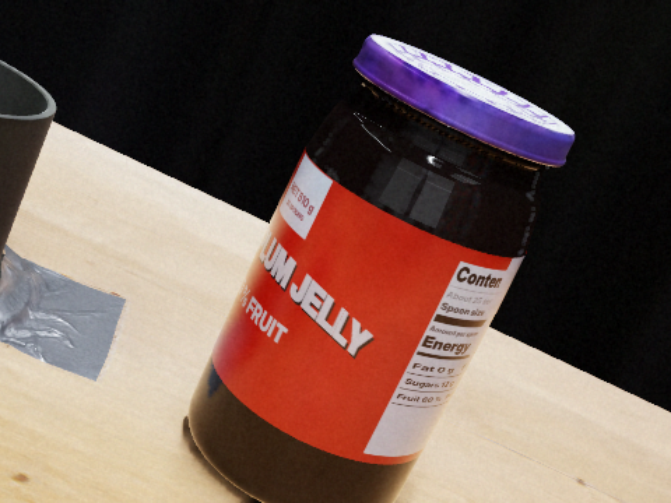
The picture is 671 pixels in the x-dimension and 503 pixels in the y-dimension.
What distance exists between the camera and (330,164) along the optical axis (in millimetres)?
299

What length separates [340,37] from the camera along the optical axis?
838 mm

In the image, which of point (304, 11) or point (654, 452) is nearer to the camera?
point (654, 452)

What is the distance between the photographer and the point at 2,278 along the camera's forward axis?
358mm

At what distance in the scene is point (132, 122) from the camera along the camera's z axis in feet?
2.642

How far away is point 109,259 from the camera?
0.441 meters

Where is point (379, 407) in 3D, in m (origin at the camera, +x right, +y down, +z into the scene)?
(0.012, 0.043, 0.305)

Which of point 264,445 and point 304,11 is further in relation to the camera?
point 304,11

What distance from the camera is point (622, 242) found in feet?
2.702

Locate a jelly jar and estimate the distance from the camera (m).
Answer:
(406, 316), 0.296 m

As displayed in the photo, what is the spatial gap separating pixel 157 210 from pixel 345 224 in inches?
9.62

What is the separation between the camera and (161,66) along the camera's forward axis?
790 mm

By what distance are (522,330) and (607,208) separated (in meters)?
0.113

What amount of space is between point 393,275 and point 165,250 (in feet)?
0.673

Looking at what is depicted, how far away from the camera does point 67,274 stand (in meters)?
0.410

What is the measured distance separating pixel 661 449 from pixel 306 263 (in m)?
0.291

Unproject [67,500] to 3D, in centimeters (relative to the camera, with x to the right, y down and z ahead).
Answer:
(-6.8, 6.3, 28.1)

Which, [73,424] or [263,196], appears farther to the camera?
[263,196]
